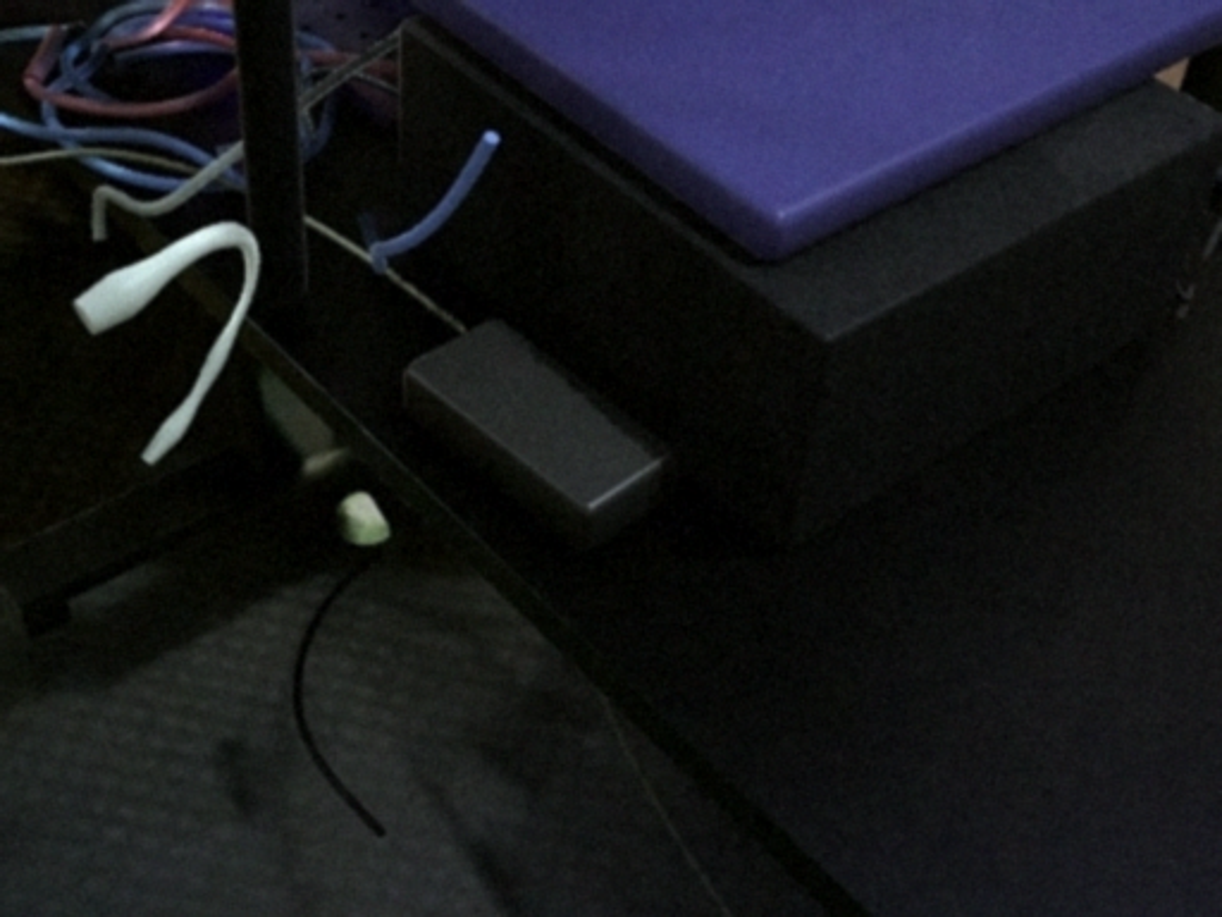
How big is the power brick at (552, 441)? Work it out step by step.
True size ≈ 13.2 cm
Opposite edges: (435, 348), (644, 515)
Apparent size = √((644 − 435)² + (515 − 348)²) = 268 px
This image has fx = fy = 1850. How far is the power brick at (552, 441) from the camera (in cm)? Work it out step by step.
Depth = focal length × true size ÷ apparent size = 1850 × 13.2 ÷ 268 = 91.1 cm
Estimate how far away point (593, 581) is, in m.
0.832
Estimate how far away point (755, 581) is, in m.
0.840
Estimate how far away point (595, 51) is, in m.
0.862
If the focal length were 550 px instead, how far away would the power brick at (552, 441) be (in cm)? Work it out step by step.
Depth = focal length × true size ÷ apparent size = 550 × 13.2 ÷ 268 = 27.1 cm
